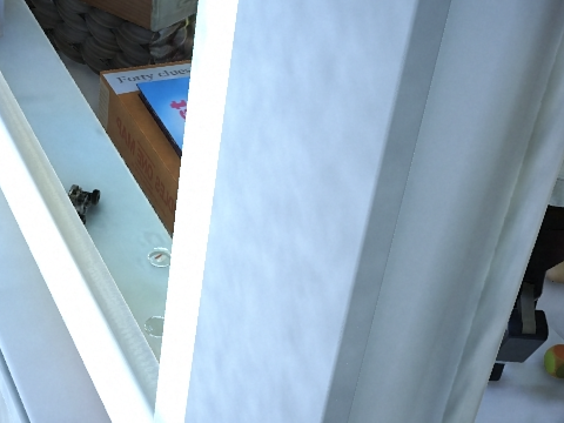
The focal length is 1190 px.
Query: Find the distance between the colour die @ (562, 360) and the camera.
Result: 90.0 cm
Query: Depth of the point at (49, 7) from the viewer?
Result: 115.5 cm
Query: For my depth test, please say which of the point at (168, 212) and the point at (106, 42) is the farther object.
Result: the point at (106, 42)
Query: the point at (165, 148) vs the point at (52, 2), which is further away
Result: the point at (52, 2)
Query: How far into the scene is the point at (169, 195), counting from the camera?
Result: 97.3 cm
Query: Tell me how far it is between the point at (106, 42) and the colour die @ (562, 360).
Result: 52.0 cm
